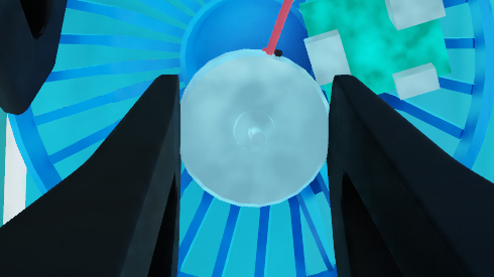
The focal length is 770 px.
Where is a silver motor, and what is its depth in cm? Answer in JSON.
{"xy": [270, 143], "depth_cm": 11.5}
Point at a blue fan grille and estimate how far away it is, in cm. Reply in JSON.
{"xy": [249, 24], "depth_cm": 16.3}
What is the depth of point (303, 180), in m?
0.116
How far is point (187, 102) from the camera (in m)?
0.115
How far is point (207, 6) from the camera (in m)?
0.152
